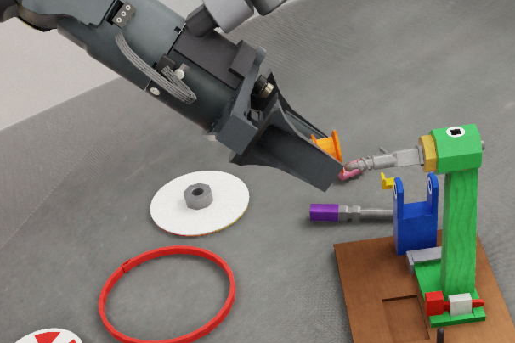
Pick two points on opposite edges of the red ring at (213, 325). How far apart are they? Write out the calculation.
Physical span ≈ 12.5 cm
Edges: (101, 317), (233, 277)
Span in pixels = √((233 − 101)² + (317 − 277)²) = 138 px
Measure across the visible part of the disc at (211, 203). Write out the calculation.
Physical span ≈ 10.4 cm
Edges: (151, 203), (248, 203)
Span in pixels = 248 − 151 = 97 px
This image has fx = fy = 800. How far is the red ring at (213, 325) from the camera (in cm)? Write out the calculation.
Depth = focal length × physical span / span in pixels = 800 × 12.5 / 138 = 72.5 cm
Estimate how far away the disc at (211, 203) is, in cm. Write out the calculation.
Depth = focal length × physical span / span in pixels = 800 × 10.4 / 97 = 85.8 cm
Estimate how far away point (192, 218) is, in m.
0.814
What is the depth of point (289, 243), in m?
0.778
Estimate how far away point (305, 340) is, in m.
0.686
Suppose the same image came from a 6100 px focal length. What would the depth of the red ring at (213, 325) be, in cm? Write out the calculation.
Depth = focal length × physical span / span in pixels = 6100 × 12.5 / 138 = 552.5 cm
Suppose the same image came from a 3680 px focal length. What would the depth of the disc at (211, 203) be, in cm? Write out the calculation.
Depth = focal length × physical span / span in pixels = 3680 × 10.4 / 97 = 394.6 cm
